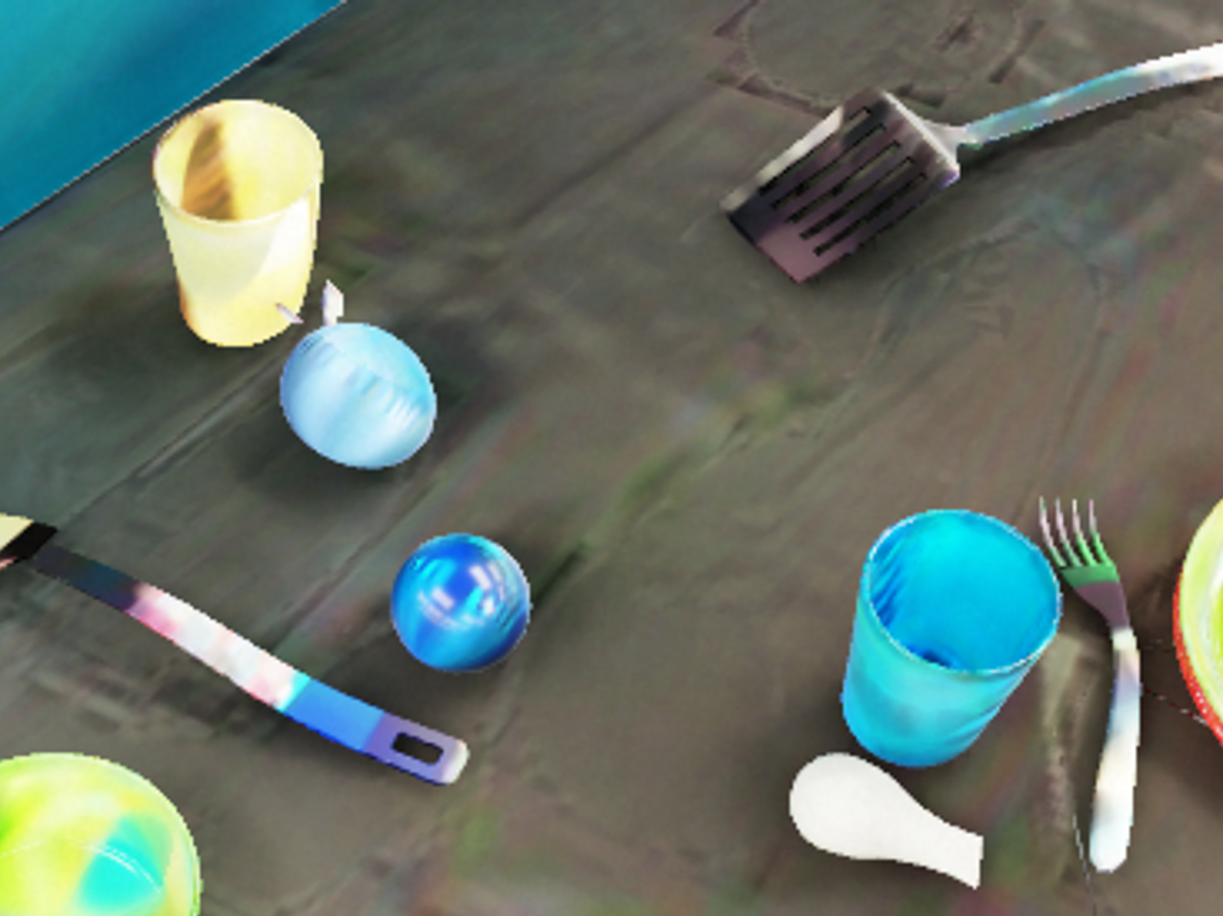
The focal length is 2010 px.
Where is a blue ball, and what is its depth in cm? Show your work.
Pixel: (471, 597)
Edges: (389, 602), (529, 602)
Span in the image = 529 - 389 = 140 px
Physical span ~ 5.6 cm
Depth = focal length * physical span / span in the image = 2010 * 5.6 / 140 = 80.4 cm
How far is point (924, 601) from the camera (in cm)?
81.6
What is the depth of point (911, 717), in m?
0.776
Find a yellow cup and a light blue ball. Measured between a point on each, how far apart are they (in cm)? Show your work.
Yellow cup: at (241, 248), depth ~ 86.2 cm
Light blue ball: at (358, 404), depth ~ 84.7 cm
Difference in the image plane ~ 8.6 cm
Depth difference = 86.2 - 84.7 = 1.5 cm
Total distance = sqrt(difference in the image plane**2 + depth difference**2) = sqrt(8.6**2 + 1.5**2) = 8.7 cm
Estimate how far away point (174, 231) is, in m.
0.869
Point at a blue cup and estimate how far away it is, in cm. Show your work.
Pixel: (988, 601)
Edges: (932, 765), (973, 513)
Span in the image = sqrt((973 - 932)**2 + (765 - 513)**2) = 255 px
Physical span ~ 10.3 cm
Depth = focal length * physical span / span in the image = 2010 * 10.3 / 255 = 81.2 cm
